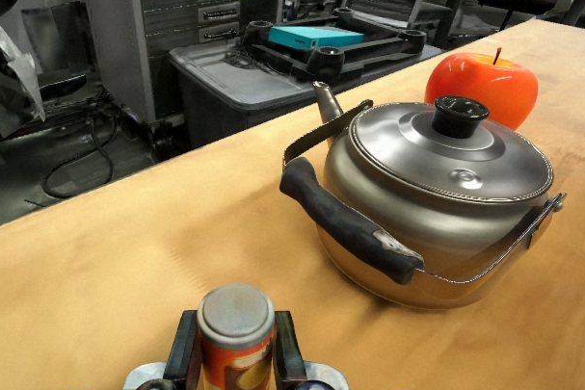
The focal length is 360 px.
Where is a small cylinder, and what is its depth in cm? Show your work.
Location: (227, 312)
Opposite edges: (200, 348), (272, 348)
Apparent span = 272 - 200 = 72 px
Physical span ~ 2.6 cm
Depth = focal length * physical span / apparent span = 360 * 2.6 / 72 = 13.0 cm
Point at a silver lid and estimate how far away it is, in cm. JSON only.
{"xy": [484, 150], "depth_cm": 17.2}
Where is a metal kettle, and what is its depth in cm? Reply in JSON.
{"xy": [471, 255], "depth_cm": 16.1}
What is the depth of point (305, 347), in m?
0.177
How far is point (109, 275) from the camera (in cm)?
20.6
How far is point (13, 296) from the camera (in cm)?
19.4
